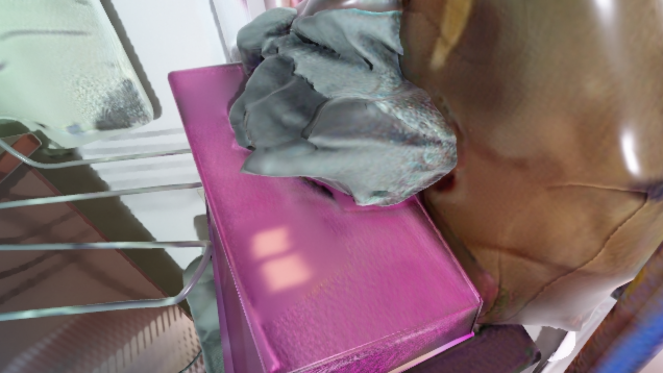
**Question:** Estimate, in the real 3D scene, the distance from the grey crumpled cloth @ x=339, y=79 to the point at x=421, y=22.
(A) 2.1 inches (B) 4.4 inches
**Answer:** (A)

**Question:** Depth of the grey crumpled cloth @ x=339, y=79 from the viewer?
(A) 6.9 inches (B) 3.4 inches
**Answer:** (A)

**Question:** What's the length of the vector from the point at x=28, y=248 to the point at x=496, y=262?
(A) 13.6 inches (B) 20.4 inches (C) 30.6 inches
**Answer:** (A)

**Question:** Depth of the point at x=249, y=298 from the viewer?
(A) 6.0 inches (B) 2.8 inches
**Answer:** (A)

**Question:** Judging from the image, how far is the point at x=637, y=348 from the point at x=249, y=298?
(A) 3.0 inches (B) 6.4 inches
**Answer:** (B)

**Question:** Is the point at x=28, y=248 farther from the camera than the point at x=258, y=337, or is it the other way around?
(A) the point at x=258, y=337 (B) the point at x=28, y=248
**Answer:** (B)

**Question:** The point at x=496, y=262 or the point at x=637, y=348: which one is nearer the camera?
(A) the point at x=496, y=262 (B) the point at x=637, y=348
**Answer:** (B)

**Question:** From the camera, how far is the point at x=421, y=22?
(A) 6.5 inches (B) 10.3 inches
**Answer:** (A)

